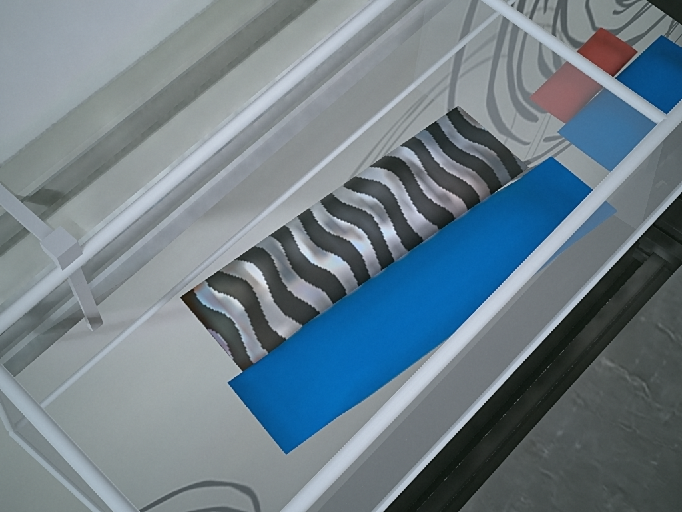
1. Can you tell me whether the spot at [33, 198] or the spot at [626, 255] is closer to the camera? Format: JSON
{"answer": "spot at [33, 198]"}
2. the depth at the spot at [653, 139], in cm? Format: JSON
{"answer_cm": 26.9}
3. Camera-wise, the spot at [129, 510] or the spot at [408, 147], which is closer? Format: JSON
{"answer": "spot at [129, 510]"}
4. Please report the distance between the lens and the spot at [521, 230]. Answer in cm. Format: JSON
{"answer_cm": 29.3}
